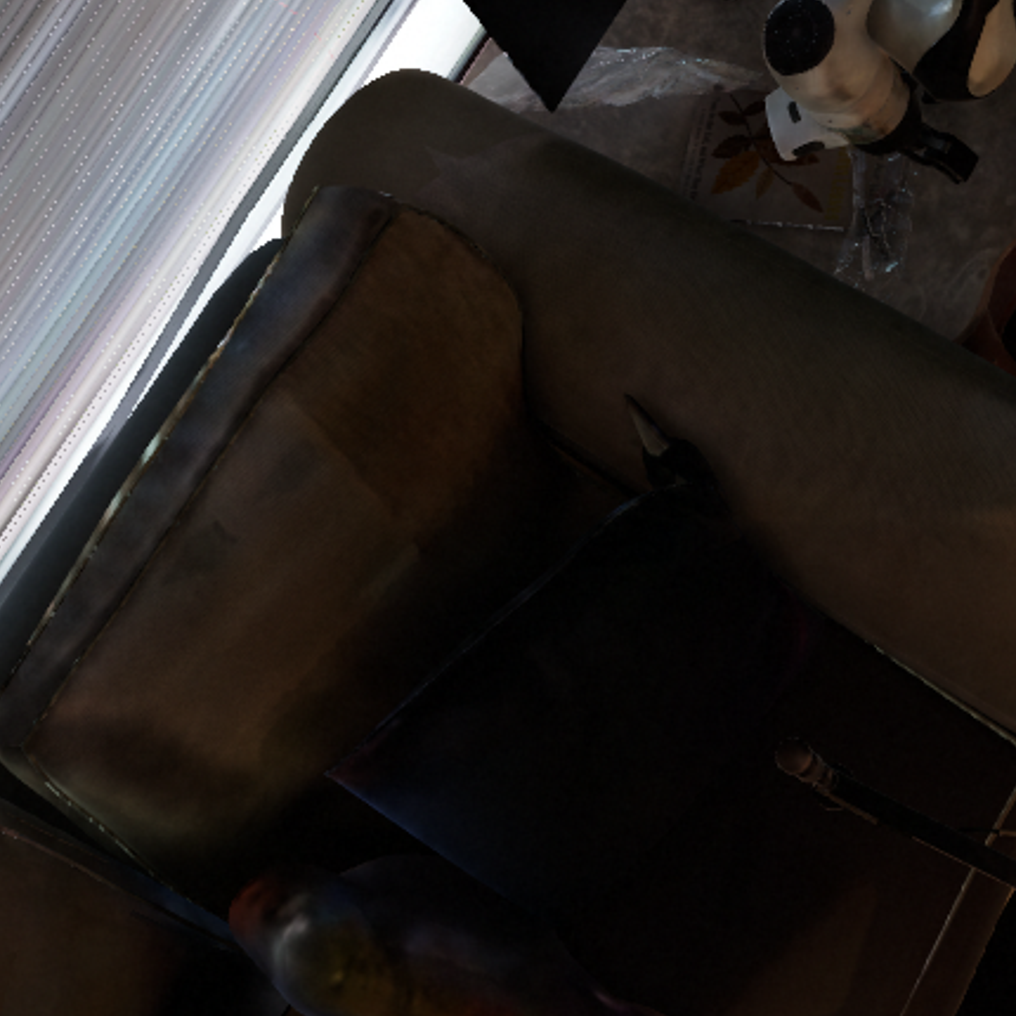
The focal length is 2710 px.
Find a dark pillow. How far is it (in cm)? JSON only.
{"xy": [554, 799], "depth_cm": 256.8}
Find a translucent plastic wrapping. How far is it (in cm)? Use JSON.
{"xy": [643, 67], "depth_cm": 285.7}
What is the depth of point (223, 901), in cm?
273.0
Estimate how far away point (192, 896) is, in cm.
271.7
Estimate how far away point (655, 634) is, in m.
2.526
